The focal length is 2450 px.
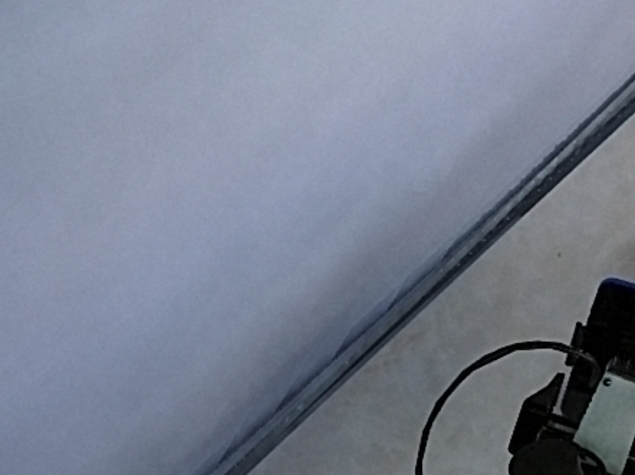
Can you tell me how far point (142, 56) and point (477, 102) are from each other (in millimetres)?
610

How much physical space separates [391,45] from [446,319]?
18.46 inches

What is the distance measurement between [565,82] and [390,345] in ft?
1.03

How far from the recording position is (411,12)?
6.645 feet

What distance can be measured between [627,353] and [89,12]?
0.68m

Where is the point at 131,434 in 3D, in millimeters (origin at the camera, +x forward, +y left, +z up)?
(2208, 168, -177)

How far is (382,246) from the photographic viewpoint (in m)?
2.35

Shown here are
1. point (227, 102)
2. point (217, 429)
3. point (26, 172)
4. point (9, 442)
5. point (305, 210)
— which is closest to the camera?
point (26, 172)

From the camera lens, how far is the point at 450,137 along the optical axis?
7.501 feet

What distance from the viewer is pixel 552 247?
96.76 inches

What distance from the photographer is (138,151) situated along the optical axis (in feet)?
6.00

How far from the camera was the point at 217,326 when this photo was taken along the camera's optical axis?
218.3 cm

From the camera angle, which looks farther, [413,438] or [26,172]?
[413,438]

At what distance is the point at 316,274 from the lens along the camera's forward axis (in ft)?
7.47

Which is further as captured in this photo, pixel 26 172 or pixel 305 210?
pixel 305 210

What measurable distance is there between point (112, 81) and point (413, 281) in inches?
32.09

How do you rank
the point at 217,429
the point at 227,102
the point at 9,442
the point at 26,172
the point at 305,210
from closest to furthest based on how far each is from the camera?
the point at 26,172 < the point at 227,102 < the point at 9,442 < the point at 305,210 < the point at 217,429

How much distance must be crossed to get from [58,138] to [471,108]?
0.65 meters

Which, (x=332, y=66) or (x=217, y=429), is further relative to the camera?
(x=217, y=429)

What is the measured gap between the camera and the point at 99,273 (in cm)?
192.3

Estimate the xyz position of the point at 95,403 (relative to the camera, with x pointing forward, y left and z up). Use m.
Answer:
(2.098, 0.190, -0.143)

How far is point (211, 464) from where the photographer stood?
95.35 inches

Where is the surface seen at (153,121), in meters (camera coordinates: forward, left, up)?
(1.811, 0.122, 0.086)
